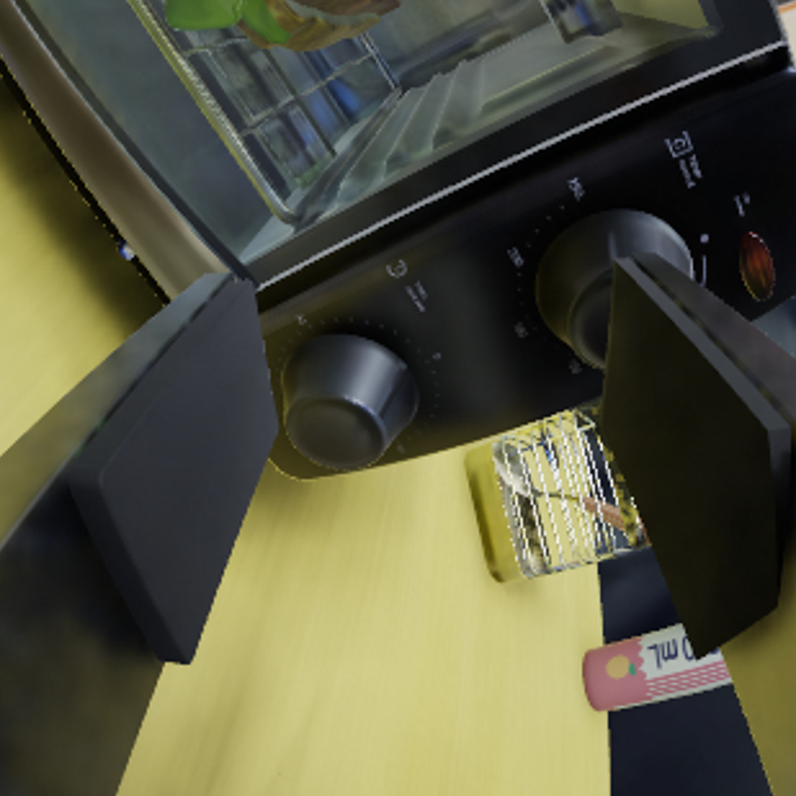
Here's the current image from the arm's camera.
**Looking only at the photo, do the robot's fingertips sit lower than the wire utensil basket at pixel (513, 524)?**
no

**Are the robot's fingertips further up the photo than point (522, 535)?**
yes

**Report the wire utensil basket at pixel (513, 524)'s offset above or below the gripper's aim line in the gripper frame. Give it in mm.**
down by 264 millimetres

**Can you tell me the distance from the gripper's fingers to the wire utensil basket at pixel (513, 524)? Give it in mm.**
369 millimetres

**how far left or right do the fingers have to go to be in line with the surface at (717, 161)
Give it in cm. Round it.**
right by 6 centimetres

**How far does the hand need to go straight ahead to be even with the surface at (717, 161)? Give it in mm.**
46 millimetres

